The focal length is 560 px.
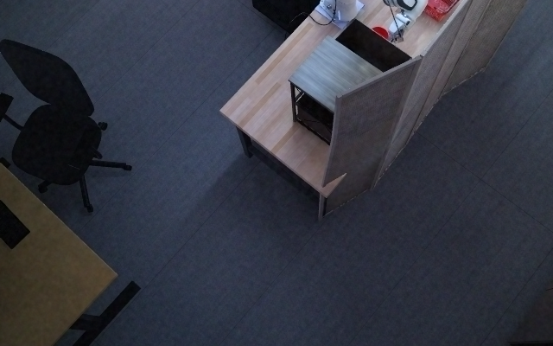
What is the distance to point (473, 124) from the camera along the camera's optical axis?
3.822 m

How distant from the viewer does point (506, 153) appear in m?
3.749

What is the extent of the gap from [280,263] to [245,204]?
454 mm

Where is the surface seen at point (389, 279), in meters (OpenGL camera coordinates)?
(0.710, -0.672, -3.546)

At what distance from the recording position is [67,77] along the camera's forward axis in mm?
2995

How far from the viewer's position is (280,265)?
142.10 inches

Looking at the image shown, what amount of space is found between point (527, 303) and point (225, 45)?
104.82 inches

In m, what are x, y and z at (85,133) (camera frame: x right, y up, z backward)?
(-1.083, 0.223, -3.201)

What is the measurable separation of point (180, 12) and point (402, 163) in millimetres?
1981

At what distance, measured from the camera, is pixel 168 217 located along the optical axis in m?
3.746

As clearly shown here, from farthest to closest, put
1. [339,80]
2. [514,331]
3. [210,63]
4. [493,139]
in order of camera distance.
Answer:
1. [210,63]
2. [493,139]
3. [514,331]
4. [339,80]

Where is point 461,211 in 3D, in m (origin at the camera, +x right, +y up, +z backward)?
(1.201, -0.249, -3.650)

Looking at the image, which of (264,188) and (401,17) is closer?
(401,17)

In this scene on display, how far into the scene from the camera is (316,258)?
3.611m

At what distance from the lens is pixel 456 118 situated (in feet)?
12.604

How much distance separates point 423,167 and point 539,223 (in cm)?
80.2

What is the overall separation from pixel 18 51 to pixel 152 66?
4.066 feet

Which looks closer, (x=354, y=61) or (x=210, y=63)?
(x=354, y=61)

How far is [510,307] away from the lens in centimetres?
345.6

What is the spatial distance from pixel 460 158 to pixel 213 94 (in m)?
1.754

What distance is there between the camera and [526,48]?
3971mm

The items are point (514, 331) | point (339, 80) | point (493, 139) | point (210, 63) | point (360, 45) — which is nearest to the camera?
point (339, 80)

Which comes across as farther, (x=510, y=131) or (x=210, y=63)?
(x=210, y=63)
